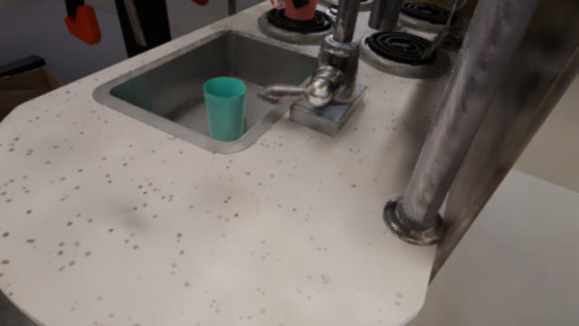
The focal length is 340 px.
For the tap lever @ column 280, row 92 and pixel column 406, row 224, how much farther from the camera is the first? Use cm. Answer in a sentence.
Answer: I'd say 7.3 cm.
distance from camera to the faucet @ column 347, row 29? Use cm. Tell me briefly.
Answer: Close to 30.6 cm.
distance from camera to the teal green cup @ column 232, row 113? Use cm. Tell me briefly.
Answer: Close to 38.6 cm.
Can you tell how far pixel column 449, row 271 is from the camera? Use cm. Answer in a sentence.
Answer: The depth is 89.2 cm.
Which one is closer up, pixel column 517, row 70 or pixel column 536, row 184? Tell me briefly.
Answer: Pixel column 517, row 70, it seems.
